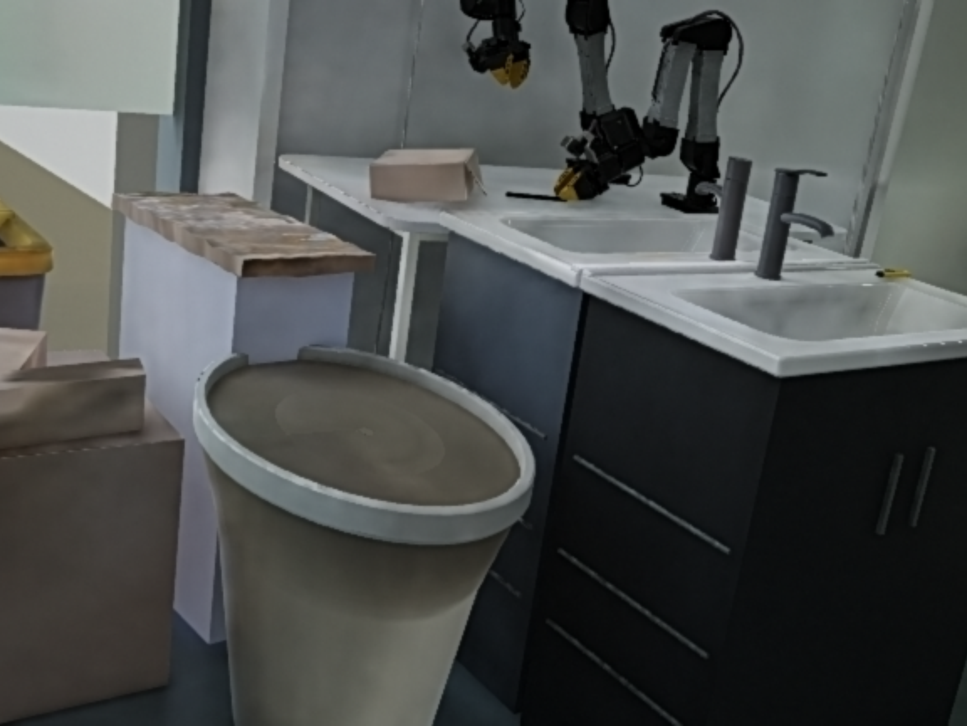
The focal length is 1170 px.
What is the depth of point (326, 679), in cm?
163.4
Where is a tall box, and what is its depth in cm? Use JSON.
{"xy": [242, 249], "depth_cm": 189.9}
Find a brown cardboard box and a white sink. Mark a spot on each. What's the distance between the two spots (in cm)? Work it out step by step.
Brown cardboard box: pixel (405, 165), depth ~ 220.6 cm
White sink: pixel (704, 237), depth ~ 239.0 cm
Gap in the image plane ~ 59.6 cm
Depth gap = 239.0 - 220.6 = 18.4 cm
Straight-line distance = sqrt(gap in the image plane**2 + depth gap**2) = sqrt(59.6**2 + 18.4**2) = 62.4 cm
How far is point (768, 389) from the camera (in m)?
1.514
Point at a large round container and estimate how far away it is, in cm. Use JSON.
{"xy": [344, 626], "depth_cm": 158.5}
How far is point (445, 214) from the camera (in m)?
2.050
